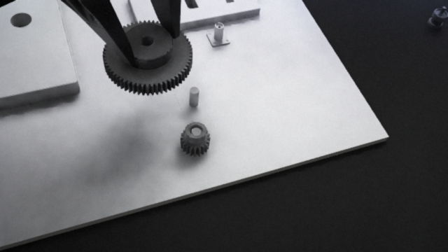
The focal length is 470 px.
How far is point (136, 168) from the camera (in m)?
0.349
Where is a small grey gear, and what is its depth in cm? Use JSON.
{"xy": [192, 145], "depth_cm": 35.1}
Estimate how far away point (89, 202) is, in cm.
33.0
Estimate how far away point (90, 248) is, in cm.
31.8
